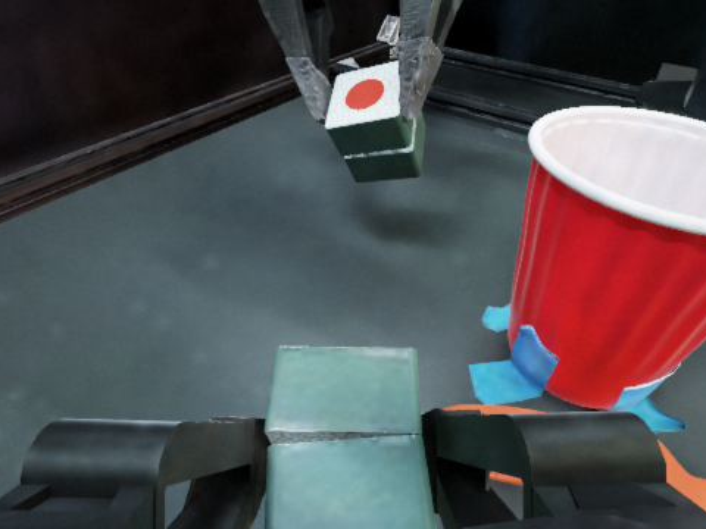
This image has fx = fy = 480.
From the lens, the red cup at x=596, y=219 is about 16.2 centimeters away.
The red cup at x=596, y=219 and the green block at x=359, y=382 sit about 10.1 centimeters from each other.
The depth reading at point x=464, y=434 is 9.7 centimeters.
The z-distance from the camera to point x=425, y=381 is 23.0 centimeters.
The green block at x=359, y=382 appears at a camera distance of 12.0 centimeters.
